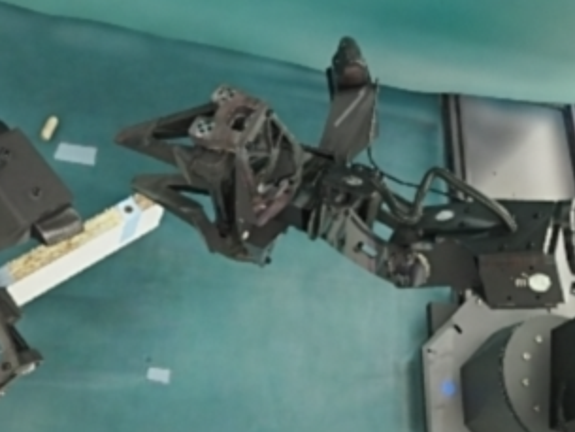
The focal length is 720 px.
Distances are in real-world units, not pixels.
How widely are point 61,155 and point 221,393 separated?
27.9 centimetres

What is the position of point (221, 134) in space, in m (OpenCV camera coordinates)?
(-0.040, -0.050, 0.441)

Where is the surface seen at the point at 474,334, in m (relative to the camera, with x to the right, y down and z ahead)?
(0.183, 0.116, 0.701)

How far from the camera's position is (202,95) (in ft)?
2.583

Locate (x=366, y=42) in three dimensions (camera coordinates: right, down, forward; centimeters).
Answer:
(9.2, -20.1, 82.4)

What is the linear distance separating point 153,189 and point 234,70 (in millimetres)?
303

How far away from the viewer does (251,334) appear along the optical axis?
2.225 feet

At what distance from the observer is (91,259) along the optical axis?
61.8cm

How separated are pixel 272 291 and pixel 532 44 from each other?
42.8 centimetres

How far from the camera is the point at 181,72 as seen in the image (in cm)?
79.3

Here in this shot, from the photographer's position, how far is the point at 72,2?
780mm

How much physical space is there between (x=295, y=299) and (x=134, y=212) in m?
0.188

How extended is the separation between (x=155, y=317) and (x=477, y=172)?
40.9 centimetres

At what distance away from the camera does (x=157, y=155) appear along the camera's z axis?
1.604 ft

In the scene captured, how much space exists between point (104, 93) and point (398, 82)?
0.334 m

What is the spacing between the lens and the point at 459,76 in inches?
33.43

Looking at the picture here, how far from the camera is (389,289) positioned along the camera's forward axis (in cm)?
73.5

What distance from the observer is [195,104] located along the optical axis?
780mm
